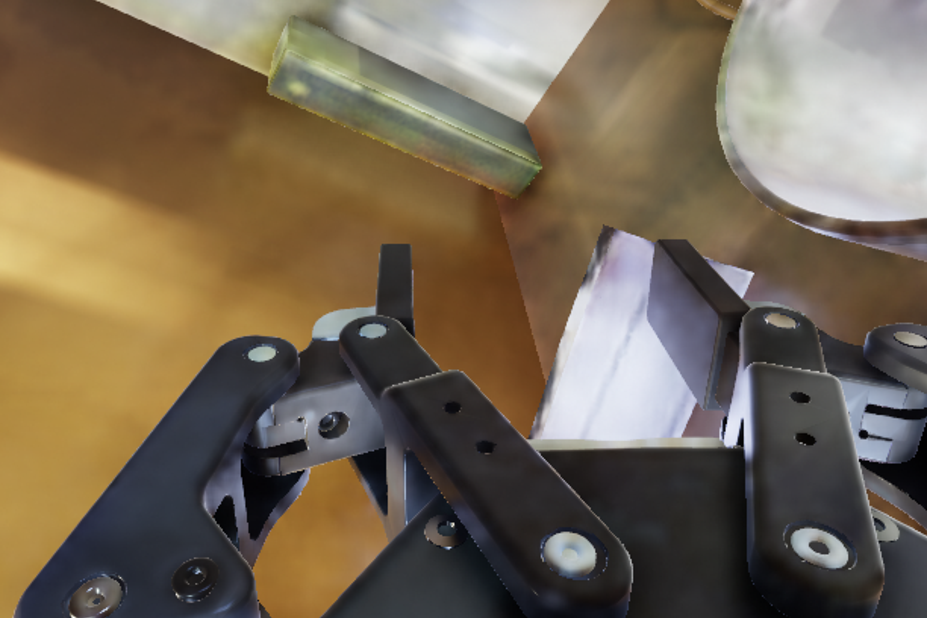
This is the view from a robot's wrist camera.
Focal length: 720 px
Question: I'd like the distance from the camera to the long thin box near (491, 147). Answer in cm. Answer in a sentence.
Answer: From where the picture was taken, the long thin box near (491, 147) is about 32.0 cm away.

Question: Estimate the physical length of the long thin box near (491, 147) from the picture. Answer in cm. Answer in a sentence.
Answer: The length of the long thin box near (491, 147) is about 12.7 cm.

